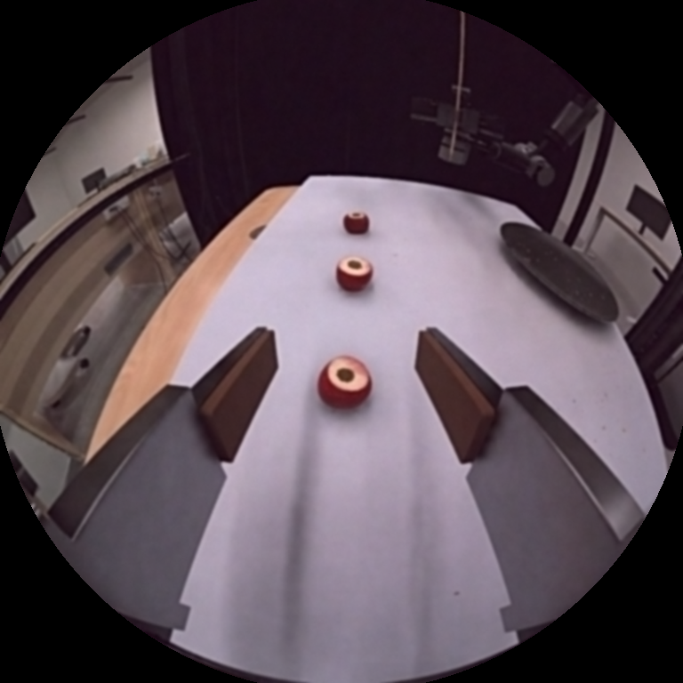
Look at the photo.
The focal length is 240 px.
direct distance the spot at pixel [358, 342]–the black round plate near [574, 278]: 330 mm
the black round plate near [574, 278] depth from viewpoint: 217 mm
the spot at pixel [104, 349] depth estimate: 917 mm
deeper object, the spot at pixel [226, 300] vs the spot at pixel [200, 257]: the spot at pixel [200, 257]
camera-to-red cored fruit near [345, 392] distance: 119 mm
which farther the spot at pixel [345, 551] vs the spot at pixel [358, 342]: the spot at pixel [358, 342]
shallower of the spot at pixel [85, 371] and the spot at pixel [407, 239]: the spot at pixel [407, 239]
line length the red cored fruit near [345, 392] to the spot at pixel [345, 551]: 82 mm
